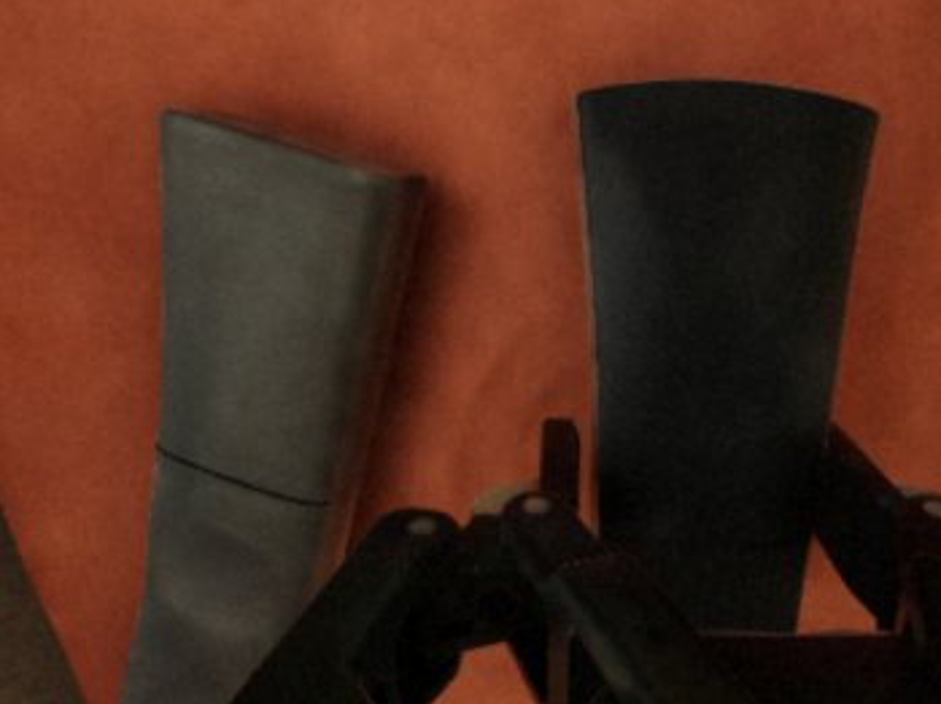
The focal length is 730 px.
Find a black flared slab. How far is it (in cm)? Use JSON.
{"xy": [721, 530], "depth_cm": 14.6}
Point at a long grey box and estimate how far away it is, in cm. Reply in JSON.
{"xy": [279, 284], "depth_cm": 14.6}
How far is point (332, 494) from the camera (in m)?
0.167
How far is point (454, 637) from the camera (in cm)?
11.4
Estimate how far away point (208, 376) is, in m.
0.157
